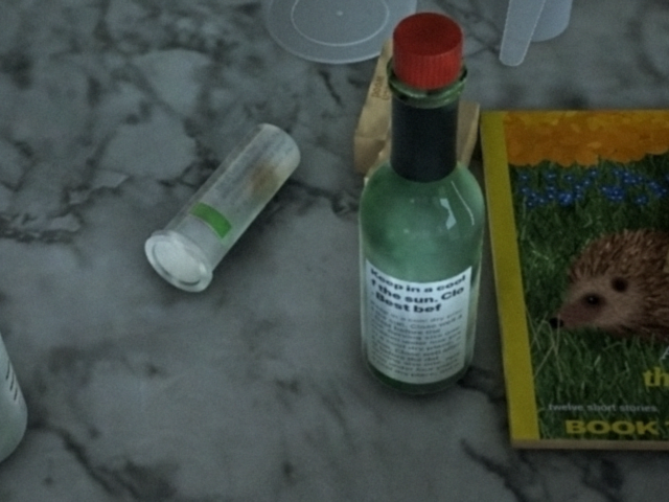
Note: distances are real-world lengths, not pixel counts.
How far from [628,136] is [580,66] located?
0.065 metres

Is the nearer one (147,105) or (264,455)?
(264,455)

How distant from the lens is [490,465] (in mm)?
534

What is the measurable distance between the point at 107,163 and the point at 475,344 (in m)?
0.211

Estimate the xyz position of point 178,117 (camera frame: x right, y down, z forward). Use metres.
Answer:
(-0.081, -0.069, 0.675)

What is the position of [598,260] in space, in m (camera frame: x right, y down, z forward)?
(0.119, 0.004, 0.592)

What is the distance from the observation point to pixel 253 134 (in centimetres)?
62.5

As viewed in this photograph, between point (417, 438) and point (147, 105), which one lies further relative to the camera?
point (147, 105)

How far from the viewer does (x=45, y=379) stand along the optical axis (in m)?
0.568

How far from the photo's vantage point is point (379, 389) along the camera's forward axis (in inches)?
22.04

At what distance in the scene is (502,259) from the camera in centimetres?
59.4

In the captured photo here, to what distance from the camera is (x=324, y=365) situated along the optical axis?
56.9cm

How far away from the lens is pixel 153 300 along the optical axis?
23.45 inches

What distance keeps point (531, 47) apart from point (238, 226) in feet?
0.680

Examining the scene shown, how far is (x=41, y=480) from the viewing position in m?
0.535

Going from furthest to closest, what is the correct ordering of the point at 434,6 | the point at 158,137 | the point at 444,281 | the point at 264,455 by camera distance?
1. the point at 434,6
2. the point at 158,137
3. the point at 264,455
4. the point at 444,281

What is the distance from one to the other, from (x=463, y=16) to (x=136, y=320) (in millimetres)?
264
